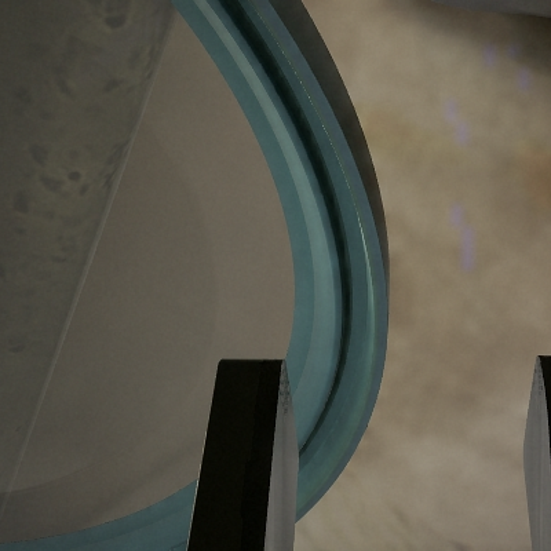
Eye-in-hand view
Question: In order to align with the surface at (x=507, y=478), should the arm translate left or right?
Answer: right

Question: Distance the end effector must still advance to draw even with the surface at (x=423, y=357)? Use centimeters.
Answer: 25.2cm

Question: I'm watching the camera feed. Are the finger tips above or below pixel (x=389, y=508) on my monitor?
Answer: above

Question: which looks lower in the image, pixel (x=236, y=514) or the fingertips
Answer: pixel (x=236, y=514)

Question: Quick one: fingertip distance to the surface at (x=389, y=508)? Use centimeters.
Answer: 30.8cm

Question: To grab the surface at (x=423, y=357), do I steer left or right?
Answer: right

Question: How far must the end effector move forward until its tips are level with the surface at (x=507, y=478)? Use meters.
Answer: 0.186m

